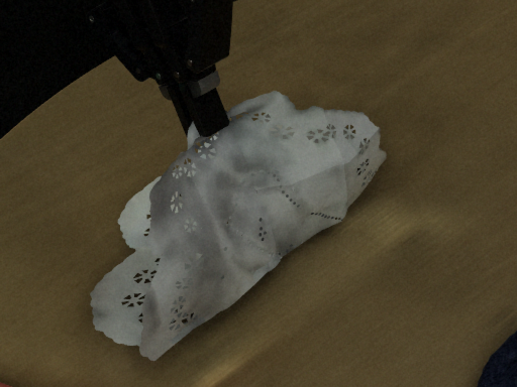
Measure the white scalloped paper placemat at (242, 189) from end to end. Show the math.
Real size ≈ 20.7 cm
Edges: (91, 306), (345, 111)
Apparent size = √((345 - 91)² + (306 - 111)²) = 320 px
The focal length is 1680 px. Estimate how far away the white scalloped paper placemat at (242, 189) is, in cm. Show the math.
Distance from the camera = focal length × real size / apparent size = 1680 × 20.7 / 320 = 108.7 cm
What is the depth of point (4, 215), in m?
1.139
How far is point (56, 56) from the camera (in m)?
2.204
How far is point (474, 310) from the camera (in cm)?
109.5
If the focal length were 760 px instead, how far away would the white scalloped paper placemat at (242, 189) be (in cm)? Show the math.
Distance from the camera = focal length × real size / apparent size = 760 × 20.7 / 320 = 49.2 cm
